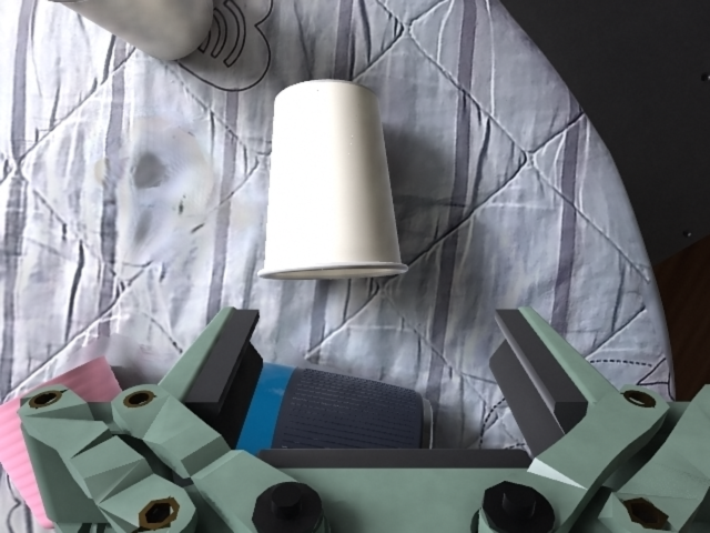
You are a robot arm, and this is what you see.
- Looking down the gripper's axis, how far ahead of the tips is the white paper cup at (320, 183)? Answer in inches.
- 1.9 in more.
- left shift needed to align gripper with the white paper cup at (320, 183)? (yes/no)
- Yes.
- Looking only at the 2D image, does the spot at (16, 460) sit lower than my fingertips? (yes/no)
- Yes.
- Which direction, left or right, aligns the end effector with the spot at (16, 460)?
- Hmm, left.
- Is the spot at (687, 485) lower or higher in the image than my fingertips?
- The spot at (687, 485) is lower in the image.
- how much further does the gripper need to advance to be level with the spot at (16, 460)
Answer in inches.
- 0.9 in.
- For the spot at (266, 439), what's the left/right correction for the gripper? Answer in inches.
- For the spot at (266, 439): 1.8 in left.
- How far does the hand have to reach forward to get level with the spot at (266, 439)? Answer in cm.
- Roughly 1.4 cm.
